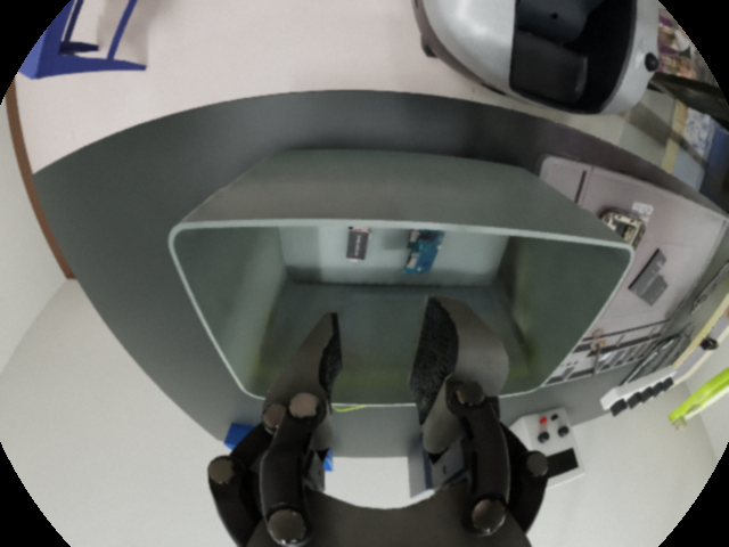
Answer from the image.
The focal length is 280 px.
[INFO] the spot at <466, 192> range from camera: 8.8 cm
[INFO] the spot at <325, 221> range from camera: 6.6 cm
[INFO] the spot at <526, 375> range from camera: 13.8 cm
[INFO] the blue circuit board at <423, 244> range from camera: 17.0 cm
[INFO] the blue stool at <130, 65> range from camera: 46.0 cm
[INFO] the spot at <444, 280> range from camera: 19.5 cm
